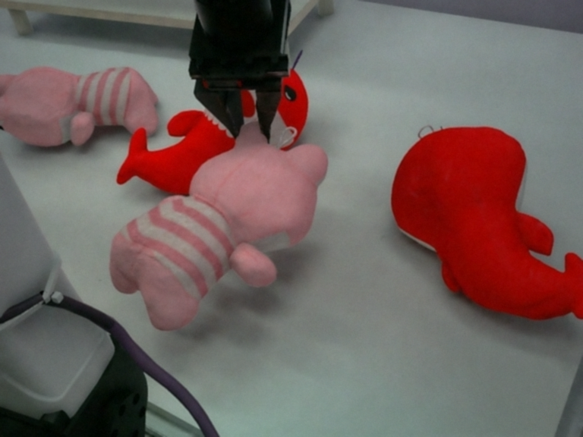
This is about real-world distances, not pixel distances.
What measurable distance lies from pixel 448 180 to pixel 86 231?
37.7cm

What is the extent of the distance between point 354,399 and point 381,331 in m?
0.068

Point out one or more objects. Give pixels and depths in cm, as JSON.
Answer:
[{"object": "red stuffed toy", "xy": [490, 242], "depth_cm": 50.6}, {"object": "pink stuffed toy", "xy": [227, 209], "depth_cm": 50.5}]

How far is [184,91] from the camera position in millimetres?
865

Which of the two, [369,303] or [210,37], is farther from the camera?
[369,303]

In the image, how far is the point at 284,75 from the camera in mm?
510

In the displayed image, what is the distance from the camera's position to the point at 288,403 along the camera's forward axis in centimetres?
50.1

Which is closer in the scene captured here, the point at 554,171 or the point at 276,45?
the point at 276,45

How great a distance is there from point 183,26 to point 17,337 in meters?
0.668

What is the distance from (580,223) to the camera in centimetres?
60.7

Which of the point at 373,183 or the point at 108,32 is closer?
the point at 373,183

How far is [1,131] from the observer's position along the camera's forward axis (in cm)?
84.2

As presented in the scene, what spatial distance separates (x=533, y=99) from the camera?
763mm

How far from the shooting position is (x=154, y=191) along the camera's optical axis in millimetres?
714

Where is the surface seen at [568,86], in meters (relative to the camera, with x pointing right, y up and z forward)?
(0.331, 0.157, 0.774)

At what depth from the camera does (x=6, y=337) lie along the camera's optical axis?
0.965 ft

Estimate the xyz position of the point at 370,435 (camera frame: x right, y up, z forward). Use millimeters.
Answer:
(58, -159, 474)

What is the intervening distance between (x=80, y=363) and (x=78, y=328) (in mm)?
18
